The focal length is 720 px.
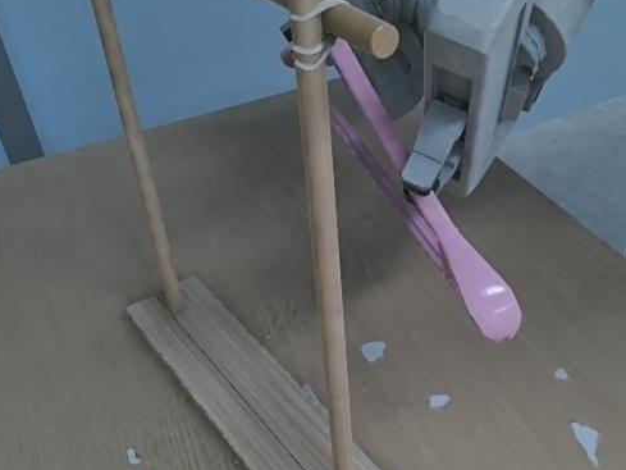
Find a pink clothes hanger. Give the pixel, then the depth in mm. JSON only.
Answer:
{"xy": [473, 282], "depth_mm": 385}

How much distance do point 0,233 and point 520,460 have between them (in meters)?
0.602

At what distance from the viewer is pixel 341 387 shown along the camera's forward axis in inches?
16.19

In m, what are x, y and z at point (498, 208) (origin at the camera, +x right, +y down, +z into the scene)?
(0.204, -0.029, 0.776)

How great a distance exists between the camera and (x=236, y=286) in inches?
28.18

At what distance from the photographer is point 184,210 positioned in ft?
2.717

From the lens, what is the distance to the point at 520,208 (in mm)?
772

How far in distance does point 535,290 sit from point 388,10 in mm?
293

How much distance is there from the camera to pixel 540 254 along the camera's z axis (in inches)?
27.86

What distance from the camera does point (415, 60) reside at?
0.656 m

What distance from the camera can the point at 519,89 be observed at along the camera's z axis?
462mm

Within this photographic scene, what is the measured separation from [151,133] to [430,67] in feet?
2.201

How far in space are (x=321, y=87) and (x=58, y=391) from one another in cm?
43.7

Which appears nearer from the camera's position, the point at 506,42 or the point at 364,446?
the point at 506,42

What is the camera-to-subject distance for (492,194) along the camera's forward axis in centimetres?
79.8

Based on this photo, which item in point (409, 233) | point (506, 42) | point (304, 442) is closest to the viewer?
point (506, 42)

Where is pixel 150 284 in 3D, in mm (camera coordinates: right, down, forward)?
(-159, 49, 730)

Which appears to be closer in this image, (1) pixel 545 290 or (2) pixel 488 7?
(2) pixel 488 7
